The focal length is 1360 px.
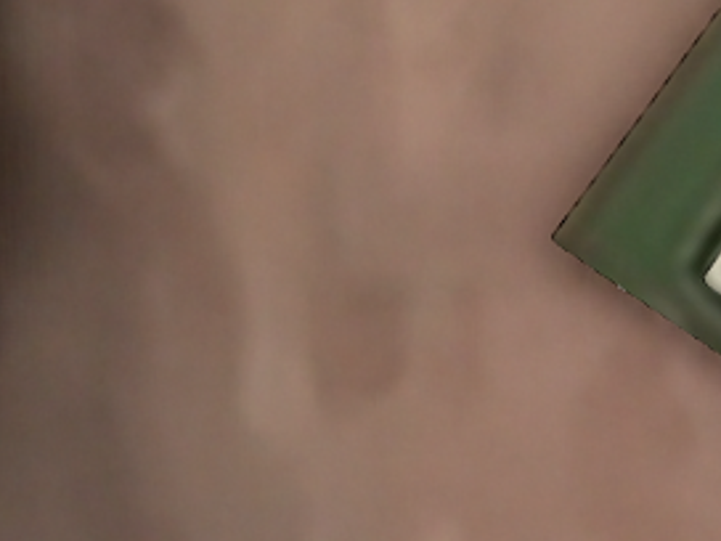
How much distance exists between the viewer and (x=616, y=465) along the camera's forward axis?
0.140 m

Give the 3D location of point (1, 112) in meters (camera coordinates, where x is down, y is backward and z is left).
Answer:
(-0.015, -0.126, 0.033)

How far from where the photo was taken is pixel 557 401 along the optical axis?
138 mm

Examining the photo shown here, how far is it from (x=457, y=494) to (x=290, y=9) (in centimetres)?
5.1

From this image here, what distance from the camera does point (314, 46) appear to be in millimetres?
129

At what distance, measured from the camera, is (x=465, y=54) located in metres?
0.131

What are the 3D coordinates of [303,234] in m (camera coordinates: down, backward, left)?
(-0.003, -0.132, 0.005)

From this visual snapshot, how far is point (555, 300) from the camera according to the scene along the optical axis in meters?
0.136

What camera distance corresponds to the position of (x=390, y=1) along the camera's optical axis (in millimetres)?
129

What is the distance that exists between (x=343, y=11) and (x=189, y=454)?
4.5 cm

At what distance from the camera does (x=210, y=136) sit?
0.424ft

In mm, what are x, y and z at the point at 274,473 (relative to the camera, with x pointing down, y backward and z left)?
(20, -135, 8)

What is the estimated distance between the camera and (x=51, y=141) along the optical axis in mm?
127

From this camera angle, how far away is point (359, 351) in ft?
0.440

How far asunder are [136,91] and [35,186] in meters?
0.013
